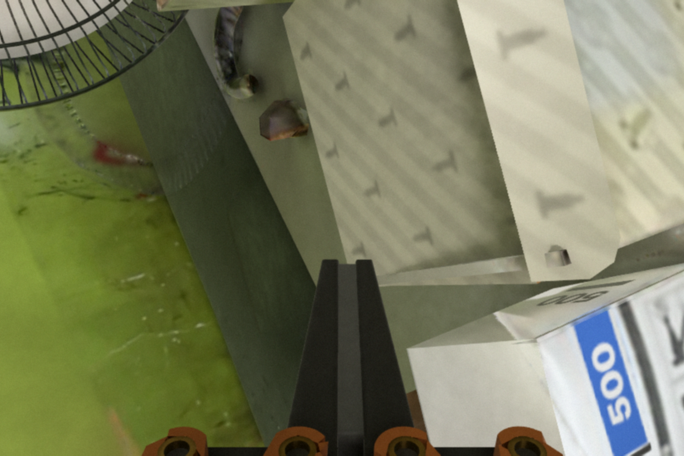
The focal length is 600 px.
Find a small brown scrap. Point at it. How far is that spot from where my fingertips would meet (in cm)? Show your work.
Where the fingertips would meet: pixel (347, 298), depth ≈ 16.4 cm
Small brown scrap: pixel (272, 122), depth ≈ 46.9 cm
Forward = object depth - fingertip depth = 46.9 - 16.4 = 30.5 cm
Right of the fingertips ≈ -5.5 cm
Down from the fingertips ≈ -10.2 cm
Total distance = √(forward² + right² + down²) = √(30.5² + (-5.5)² + (-10.2)²) = 32.6 cm
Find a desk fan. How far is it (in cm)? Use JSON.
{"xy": [17, 36], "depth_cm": 35.1}
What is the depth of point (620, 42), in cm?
17.6
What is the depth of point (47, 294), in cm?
91.6
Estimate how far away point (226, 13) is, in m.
0.533
